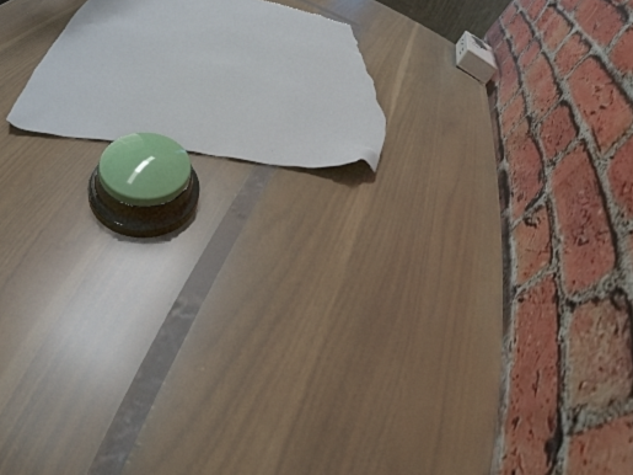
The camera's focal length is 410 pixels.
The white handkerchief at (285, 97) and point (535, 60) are 0.442 metres apart.
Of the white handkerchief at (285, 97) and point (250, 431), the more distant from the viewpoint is the white handkerchief at (285, 97).
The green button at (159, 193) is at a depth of 0.262 metres.
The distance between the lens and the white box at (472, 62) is 0.698 metres.
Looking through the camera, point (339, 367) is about 0.275 metres away.
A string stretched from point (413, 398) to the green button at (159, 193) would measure 0.235 metres.
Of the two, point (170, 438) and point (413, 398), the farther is point (413, 398).
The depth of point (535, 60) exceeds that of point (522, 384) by 0.274 metres.
